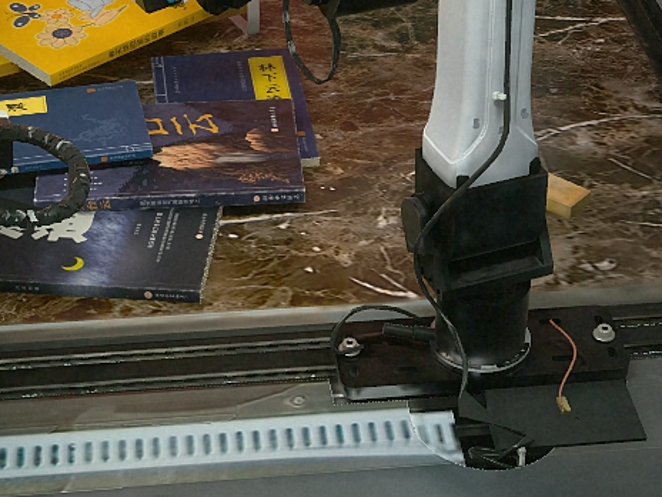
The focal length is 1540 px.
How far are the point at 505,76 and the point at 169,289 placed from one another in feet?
1.057

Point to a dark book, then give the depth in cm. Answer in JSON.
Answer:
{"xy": [131, 259], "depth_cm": 114.9}

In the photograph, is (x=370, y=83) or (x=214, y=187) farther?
(x=370, y=83)

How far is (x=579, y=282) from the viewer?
45.28 inches

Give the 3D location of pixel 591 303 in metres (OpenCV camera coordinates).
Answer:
(0.195, 0.041, 1.152)

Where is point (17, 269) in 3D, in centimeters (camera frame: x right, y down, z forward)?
(-23.2, 1.5, 113.9)

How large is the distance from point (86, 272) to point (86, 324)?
45mm

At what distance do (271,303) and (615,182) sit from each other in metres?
0.319

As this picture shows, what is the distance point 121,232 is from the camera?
117.6 cm

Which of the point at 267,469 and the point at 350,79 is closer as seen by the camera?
the point at 267,469

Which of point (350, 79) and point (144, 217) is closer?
point (144, 217)

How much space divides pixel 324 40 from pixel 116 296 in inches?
16.38

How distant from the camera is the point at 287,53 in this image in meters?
1.402

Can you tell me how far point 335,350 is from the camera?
1047 millimetres

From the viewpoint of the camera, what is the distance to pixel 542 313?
3.592ft

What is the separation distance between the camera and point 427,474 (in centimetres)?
98.4

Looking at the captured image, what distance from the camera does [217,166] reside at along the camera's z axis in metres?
1.226

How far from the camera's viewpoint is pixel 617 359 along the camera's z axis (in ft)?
3.463
